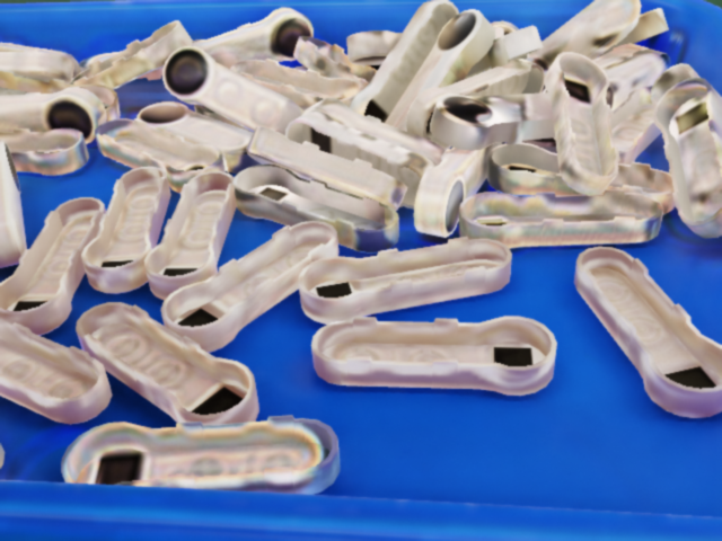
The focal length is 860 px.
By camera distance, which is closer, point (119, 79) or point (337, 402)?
point (337, 402)

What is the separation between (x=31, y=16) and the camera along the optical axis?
1.122 feet

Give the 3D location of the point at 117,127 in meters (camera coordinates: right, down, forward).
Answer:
(-0.084, -0.049, 0.297)

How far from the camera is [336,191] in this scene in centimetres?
25.0

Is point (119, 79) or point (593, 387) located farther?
point (119, 79)

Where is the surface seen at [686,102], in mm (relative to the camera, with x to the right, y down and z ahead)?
(98, -51, 259)

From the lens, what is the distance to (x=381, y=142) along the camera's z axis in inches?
10.09

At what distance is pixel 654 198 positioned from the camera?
0.781 ft

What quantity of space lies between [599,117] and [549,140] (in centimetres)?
1.7

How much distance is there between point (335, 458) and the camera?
0.171 metres

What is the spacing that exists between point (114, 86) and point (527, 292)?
176 mm

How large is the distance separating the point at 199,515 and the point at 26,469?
2.44 inches

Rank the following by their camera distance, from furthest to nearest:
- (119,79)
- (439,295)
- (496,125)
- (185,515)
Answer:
(119,79) > (496,125) > (439,295) > (185,515)

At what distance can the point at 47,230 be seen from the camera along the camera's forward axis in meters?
0.244

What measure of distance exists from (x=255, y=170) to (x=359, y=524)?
0.149 metres

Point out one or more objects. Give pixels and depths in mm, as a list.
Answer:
- off-white plastic casing [510,228]: 231 mm

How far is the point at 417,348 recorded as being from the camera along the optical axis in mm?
203

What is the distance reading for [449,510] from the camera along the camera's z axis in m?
0.138
